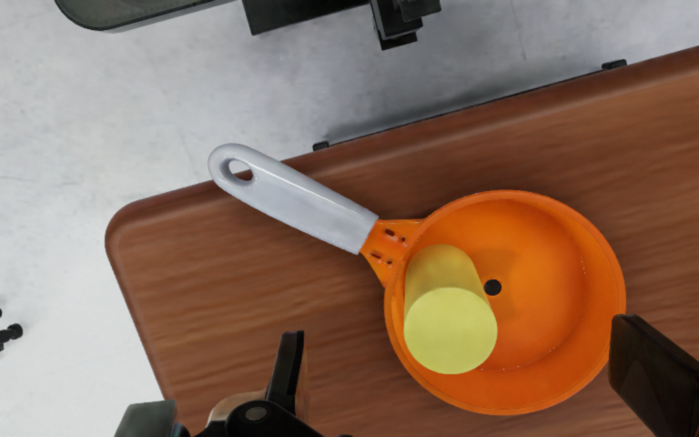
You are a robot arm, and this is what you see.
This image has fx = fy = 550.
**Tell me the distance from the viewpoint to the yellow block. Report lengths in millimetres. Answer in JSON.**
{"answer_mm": 175}

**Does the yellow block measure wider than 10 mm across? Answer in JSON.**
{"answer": true}

